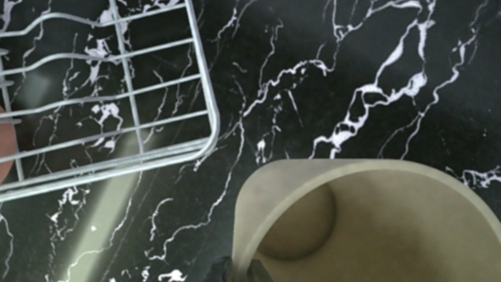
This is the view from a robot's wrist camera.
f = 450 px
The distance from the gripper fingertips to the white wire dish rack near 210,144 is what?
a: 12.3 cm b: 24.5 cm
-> a
